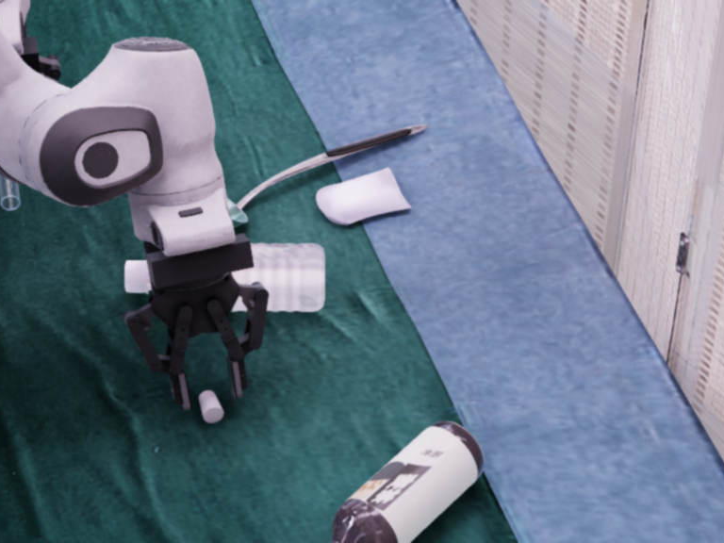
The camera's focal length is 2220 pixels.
**Question:** How far into the scene is the dark brown bottle at (407, 479), counting from the camera?
**Answer:** 196 cm or so.

**Question:** Looking at this photo, what's the depth of the ladle at (387, 136)?
**Answer:** Roughly 236 cm.

**Question:** Looking at this photo, what's the depth of the point at (360, 318)?
**Answer:** Estimated at 219 cm.

**Question:** Which of the point at (459, 74) and the point at (131, 473) is the camera farther from?
**Answer:** Probably the point at (459, 74).

**Question:** From where this photo was taken, how far away is the point at (388, 487)?
**Answer:** Depth: 195 cm.

